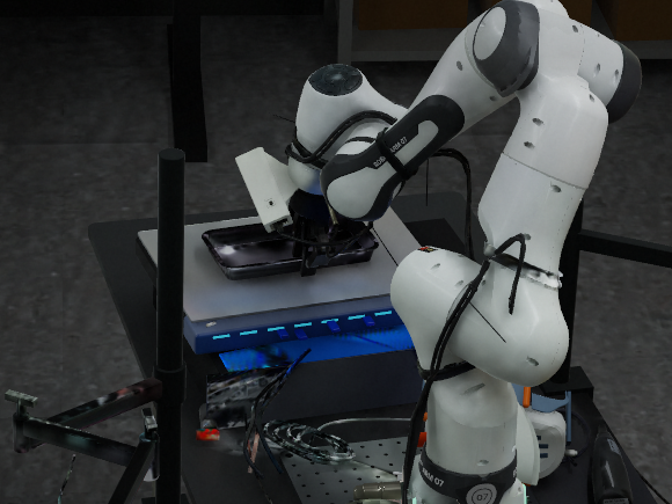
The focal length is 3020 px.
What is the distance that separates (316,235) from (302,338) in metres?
0.144

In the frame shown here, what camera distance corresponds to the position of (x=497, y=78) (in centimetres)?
361.9

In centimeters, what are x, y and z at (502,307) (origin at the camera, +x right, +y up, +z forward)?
(19.6, -6.6, 355.8)

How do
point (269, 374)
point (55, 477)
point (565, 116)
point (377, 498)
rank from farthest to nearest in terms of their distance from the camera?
point (55, 477)
point (269, 374)
point (377, 498)
point (565, 116)

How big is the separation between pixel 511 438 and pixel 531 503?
0.894 feet

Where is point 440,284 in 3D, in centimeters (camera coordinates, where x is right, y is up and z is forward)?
(12.6, -3.9, 362.1)

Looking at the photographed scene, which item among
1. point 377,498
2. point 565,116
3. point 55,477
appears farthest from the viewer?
point 55,477

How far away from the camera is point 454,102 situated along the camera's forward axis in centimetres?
380.1

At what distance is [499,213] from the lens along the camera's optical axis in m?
3.582

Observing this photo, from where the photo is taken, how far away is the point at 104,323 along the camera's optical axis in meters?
5.840

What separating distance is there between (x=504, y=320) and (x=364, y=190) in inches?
16.34

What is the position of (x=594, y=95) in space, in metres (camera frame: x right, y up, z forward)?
(0.309, 0.187, 3.600)

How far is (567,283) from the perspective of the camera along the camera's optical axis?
4149 mm

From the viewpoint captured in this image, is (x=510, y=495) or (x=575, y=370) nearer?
(x=510, y=495)

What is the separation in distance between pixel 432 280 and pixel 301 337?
0.512 metres

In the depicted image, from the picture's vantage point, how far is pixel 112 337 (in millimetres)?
5794

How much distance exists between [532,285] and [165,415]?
546mm

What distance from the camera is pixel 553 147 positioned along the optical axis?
356.3 cm

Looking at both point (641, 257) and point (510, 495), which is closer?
point (510, 495)

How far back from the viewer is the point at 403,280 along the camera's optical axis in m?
3.660

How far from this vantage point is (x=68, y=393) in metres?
5.609

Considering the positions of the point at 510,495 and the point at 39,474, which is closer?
the point at 510,495

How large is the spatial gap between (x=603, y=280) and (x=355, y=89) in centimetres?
216.9
